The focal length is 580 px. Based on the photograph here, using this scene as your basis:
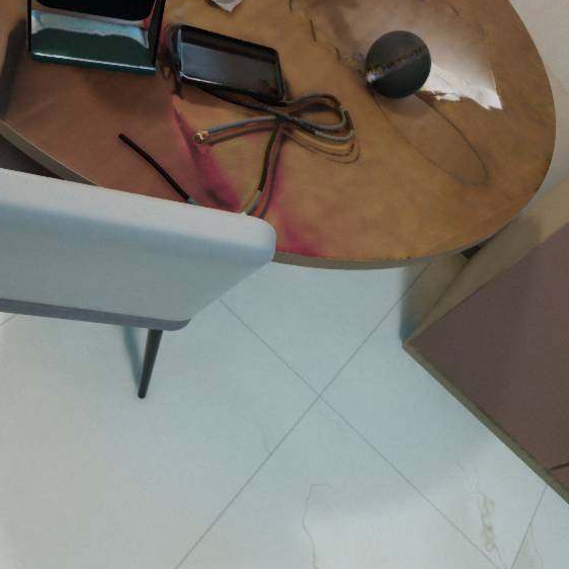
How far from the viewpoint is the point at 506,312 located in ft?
4.37

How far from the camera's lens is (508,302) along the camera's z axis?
4.303ft

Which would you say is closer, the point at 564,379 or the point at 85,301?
the point at 85,301

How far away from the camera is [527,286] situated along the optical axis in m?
1.25

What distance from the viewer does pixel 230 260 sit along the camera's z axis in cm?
57.3

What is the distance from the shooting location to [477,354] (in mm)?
1469

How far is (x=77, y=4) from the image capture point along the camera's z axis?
0.71m

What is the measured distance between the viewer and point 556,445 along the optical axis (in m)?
1.48

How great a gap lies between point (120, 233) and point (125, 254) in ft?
0.18

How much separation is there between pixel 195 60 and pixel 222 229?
35.4 cm

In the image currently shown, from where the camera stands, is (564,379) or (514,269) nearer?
(514,269)

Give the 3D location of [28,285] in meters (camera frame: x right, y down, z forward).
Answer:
(-0.334, 0.000, 0.766)

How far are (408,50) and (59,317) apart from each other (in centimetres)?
67.8

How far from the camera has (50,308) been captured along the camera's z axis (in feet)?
2.99

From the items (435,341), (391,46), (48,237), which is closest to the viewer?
(48,237)

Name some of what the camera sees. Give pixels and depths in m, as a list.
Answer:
- chair [18, 219]: 0.501 m
- dark grey ball [390, 61]: 0.835 m
- looped cable [301, 124]: 0.783 m
- black shallow rectangular tray [199, 59]: 0.787 m

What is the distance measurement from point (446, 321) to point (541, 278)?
298mm

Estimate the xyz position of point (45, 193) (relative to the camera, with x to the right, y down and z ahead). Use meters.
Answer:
(-0.204, -0.078, 0.496)
